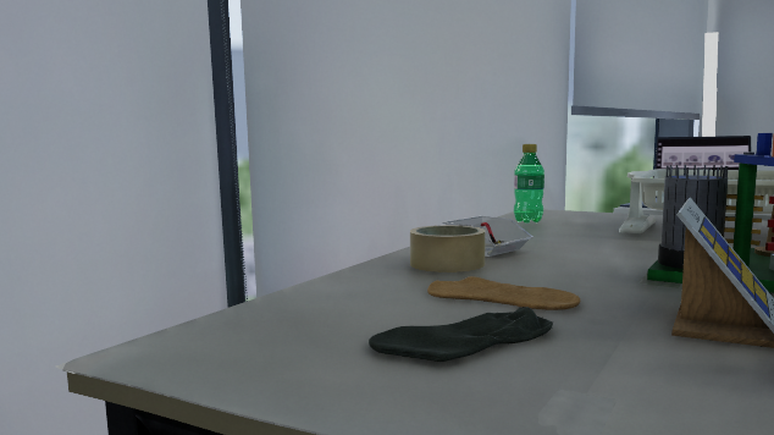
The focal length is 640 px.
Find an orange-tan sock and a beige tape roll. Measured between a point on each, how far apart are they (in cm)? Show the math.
Orange-tan sock: at (542, 298), depth: about 69.7 cm
Beige tape roll: at (459, 253), depth: about 85.3 cm
Difference across the image: about 9.3 cm
Depth difference = 85.3 - 69.7 = 15.6 cm
Straight-line distance = sqrt(difference across the image^2 + depth difference^2) = sqrt(9.3^2 + 15.6^2) = 18.2 cm
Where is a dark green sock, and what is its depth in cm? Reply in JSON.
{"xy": [453, 343], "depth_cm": 54.8}
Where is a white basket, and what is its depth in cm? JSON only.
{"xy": [640, 180], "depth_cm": 110.1}
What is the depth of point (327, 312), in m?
0.671
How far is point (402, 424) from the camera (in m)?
0.410
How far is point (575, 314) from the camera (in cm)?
65.3
